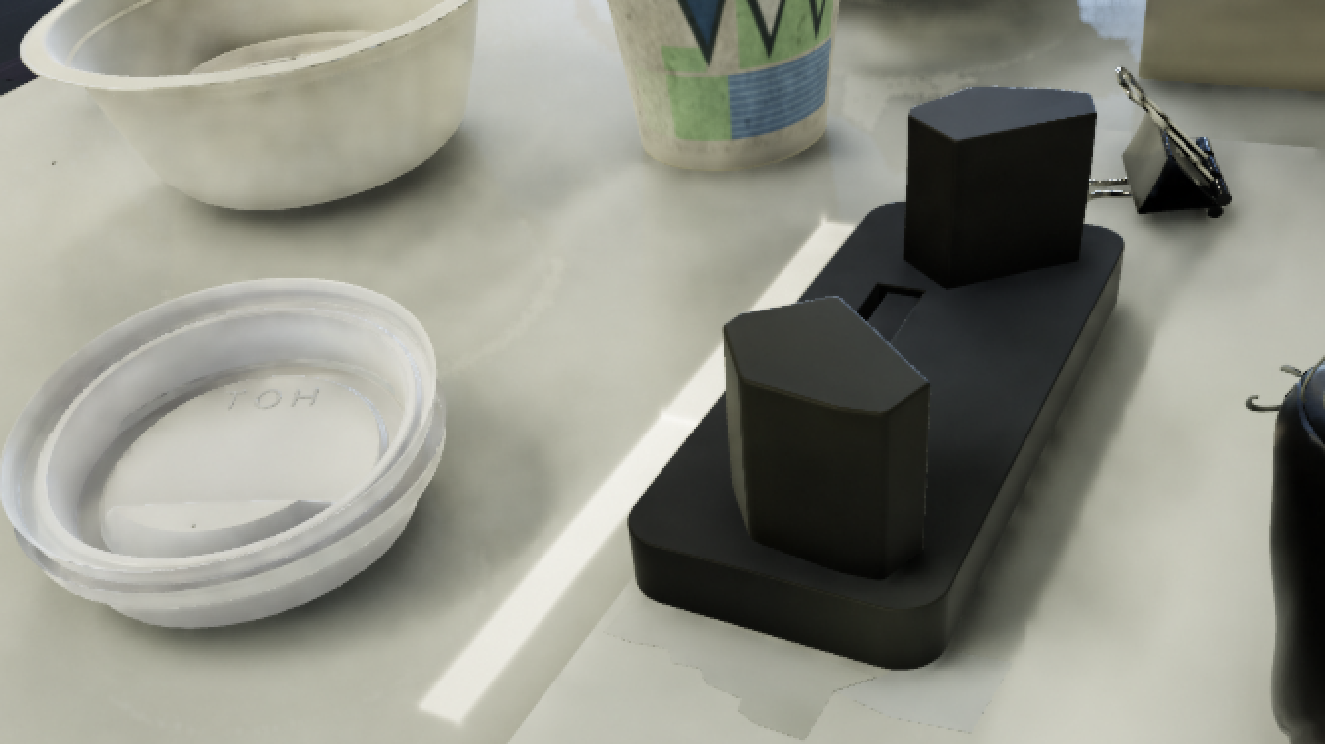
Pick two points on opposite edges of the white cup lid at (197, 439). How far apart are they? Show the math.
Real size ≈ 9.4 cm
Edges: (2, 505), (436, 360)
Apparent size = sqrt((436 - 2)^2 + (505 - 360)^2) = 458 px
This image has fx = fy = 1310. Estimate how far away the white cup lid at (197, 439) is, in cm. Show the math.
Depth = focal length * real size / apparent size = 1310 * 9.4 / 458 = 26.9 cm
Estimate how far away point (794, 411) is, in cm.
20.5
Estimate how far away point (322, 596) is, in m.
0.27
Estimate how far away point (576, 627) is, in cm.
24.9
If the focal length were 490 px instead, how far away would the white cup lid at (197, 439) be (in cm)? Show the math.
Depth = focal length * real size / apparent size = 490 * 9.4 / 458 = 10.1 cm
